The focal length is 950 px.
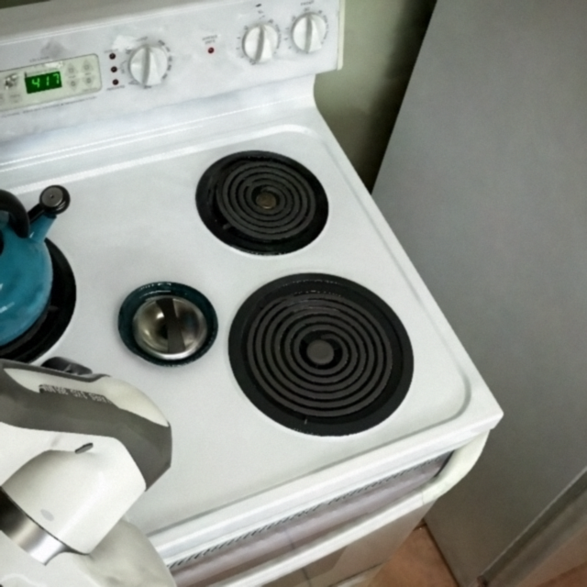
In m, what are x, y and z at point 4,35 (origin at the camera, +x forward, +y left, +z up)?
(1.133, 0.346, 0.308)

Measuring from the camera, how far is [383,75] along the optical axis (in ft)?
5.70

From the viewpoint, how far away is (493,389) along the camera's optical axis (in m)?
1.66

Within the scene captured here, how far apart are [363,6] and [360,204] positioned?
383mm

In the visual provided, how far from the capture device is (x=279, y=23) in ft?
4.22

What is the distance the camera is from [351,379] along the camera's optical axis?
3.972 feet

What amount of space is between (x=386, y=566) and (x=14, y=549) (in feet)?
4.82

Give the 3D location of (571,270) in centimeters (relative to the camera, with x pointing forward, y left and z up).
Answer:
(136.9, -40.2, 3.4)

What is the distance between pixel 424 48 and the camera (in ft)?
5.11

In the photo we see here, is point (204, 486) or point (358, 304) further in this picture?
point (358, 304)

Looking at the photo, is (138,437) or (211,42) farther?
(211,42)

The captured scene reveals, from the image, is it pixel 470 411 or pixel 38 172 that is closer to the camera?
pixel 470 411

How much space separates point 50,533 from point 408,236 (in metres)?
1.21

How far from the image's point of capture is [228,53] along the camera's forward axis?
4.189 feet

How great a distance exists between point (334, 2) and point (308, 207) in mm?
288

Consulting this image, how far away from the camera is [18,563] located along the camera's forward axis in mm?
663

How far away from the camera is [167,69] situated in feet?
4.10
